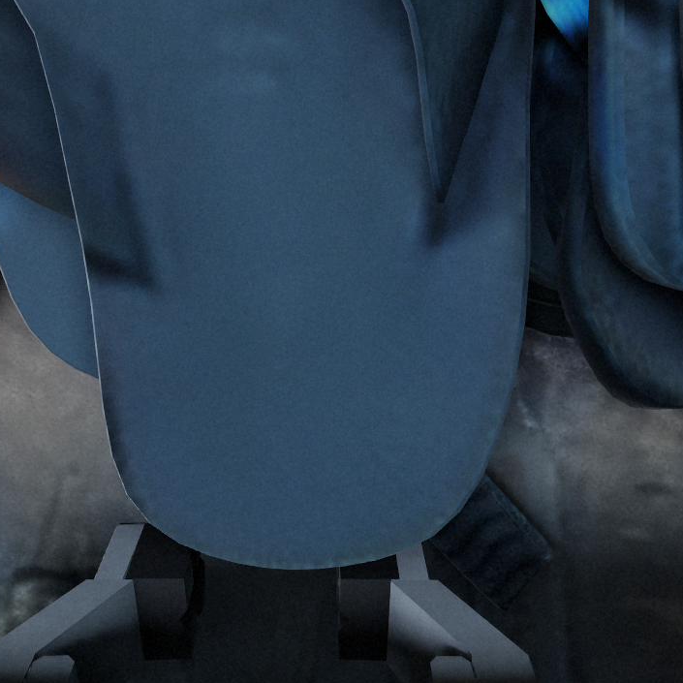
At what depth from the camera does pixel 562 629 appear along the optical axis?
212 millimetres

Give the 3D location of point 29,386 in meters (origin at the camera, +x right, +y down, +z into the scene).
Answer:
(-0.091, 0.013, 0.204)

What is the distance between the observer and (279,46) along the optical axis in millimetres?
96

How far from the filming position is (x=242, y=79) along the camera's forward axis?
0.10 m

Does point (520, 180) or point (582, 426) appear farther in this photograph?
point (582, 426)

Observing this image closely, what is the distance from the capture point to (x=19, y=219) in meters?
0.12

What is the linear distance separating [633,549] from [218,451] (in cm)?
15.2

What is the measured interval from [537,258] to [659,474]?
0.327ft

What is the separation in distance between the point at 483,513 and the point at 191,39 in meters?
0.14

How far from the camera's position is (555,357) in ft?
0.68

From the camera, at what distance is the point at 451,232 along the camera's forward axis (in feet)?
0.33

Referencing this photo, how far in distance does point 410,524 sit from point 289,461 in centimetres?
2.1

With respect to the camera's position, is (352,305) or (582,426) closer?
(352,305)

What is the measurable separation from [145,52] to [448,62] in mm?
42

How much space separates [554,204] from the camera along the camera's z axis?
0.14 m

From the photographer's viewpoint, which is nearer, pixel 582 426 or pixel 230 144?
pixel 230 144

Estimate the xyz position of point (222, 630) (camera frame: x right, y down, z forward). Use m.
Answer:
(-0.036, 0.088, 0.210)

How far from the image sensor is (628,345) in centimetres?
13.6

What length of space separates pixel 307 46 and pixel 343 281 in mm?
31

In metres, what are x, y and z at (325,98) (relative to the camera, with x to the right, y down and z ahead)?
(-0.002, -0.032, 0.097)

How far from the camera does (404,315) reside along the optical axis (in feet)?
0.34
